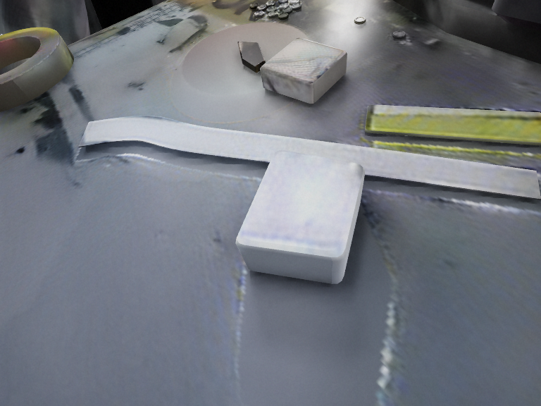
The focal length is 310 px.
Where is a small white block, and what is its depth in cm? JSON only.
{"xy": [297, 200], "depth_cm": 13.8}
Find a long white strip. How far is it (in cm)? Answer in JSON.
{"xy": [213, 141], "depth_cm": 20.5}
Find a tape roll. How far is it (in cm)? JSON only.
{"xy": [15, 88], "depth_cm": 26.9}
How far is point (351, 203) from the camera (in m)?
0.133
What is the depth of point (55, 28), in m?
0.396
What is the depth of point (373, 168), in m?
0.175
